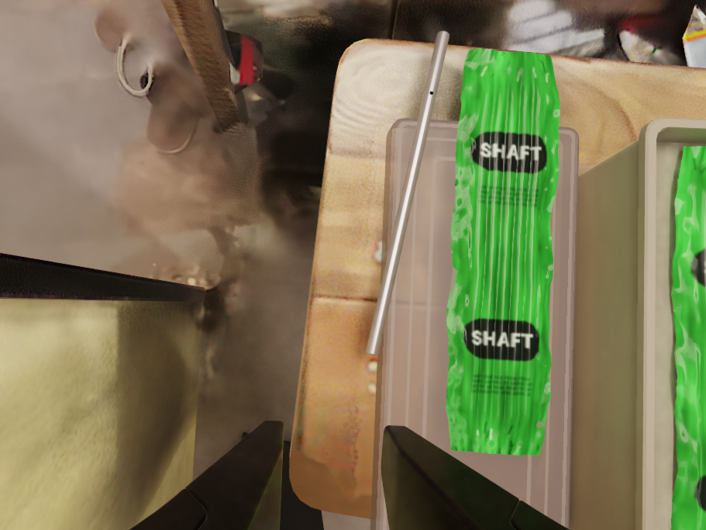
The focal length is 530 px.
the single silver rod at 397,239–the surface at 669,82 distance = 9 inches
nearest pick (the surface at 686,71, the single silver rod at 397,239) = The single silver rod at 397,239
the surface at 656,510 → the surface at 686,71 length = 11 inches
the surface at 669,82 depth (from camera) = 15 inches
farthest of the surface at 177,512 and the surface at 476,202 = The surface at 476,202
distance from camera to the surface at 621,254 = 12 inches
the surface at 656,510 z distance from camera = 11 inches
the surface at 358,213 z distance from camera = 14 inches
